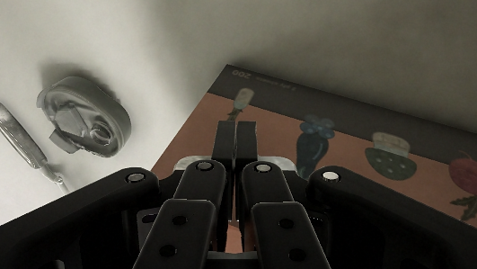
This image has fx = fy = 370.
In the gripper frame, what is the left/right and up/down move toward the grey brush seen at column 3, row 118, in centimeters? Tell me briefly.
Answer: You'd move 25.3cm left and 7.7cm down.
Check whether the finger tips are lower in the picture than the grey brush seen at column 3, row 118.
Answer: Yes.
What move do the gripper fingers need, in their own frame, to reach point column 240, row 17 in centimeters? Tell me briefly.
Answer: 0.2cm right, 4.2cm up and 10.8cm forward from the fingertips.
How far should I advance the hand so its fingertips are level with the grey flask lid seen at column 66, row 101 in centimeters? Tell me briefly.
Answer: Roughly 18.1cm ahead of the tips.
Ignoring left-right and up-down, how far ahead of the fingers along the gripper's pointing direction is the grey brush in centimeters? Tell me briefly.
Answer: 23.2cm ahead.
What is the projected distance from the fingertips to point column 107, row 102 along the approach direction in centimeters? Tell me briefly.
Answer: 17.1cm from the fingertips.
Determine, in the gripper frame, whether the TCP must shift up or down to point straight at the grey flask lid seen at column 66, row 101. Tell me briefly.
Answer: It's down.
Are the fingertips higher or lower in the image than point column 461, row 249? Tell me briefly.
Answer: In the image, the fingertips appear higher than point column 461, row 249.
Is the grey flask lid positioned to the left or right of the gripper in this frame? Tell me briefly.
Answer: My answer: left.
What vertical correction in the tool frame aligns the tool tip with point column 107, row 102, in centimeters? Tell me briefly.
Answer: Go 3.8cm down.
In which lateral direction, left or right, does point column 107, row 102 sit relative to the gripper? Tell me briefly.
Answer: Left, I think.
